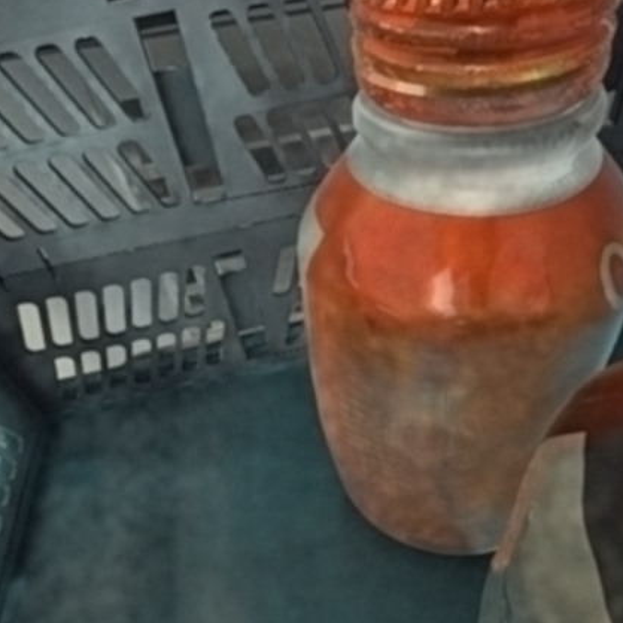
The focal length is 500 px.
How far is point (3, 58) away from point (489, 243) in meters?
0.119

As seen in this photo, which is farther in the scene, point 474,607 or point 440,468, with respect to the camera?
point 474,607

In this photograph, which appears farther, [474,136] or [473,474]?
[473,474]

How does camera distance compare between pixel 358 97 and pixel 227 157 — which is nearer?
pixel 358 97

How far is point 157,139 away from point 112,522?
0.368ft

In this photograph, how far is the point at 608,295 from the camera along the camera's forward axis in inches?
2.86

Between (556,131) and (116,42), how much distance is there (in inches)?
3.82

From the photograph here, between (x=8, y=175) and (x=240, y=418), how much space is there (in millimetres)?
98

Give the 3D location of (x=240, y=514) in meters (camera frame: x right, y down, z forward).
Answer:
(-0.021, 0.061, 0.150)

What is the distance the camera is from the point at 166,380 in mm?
186

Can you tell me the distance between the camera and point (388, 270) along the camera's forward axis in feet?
0.248

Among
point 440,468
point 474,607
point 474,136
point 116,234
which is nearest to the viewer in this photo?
point 474,136

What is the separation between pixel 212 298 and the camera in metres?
0.167

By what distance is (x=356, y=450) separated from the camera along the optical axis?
0.105 metres

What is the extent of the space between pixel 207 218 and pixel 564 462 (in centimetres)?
12.1

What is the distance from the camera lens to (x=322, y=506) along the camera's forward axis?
14.8 cm

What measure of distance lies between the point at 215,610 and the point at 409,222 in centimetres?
11.5

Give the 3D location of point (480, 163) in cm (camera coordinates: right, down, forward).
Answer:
(2.3, -2.0, 6.7)

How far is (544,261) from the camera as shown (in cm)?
7.0

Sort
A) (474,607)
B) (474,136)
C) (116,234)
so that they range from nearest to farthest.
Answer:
1. (474,136)
2. (474,607)
3. (116,234)

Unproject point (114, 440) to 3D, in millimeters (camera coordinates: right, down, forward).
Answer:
(-68, 45, 178)

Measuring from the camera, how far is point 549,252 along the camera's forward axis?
71 mm

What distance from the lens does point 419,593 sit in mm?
126
